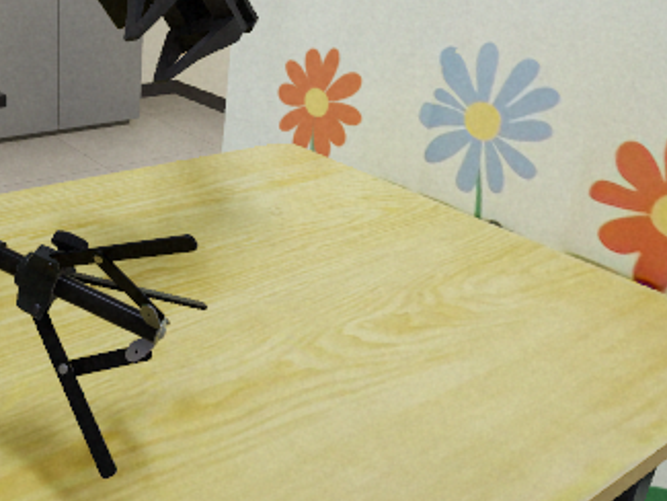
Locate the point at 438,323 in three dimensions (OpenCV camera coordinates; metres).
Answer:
(0.075, 0.059, 0.677)

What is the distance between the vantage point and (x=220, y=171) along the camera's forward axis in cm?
93.8

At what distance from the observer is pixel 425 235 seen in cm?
84.5

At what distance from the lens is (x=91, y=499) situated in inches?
16.49

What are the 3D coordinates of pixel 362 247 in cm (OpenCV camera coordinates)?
(1.7, -0.6, 79.2)

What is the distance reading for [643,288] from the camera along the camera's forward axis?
0.805m

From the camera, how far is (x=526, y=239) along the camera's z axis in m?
0.875

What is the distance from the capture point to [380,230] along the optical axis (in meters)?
0.838

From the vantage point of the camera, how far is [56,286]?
40.9 cm

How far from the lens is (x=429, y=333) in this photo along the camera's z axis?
65.9 centimetres

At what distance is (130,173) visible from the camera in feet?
2.913
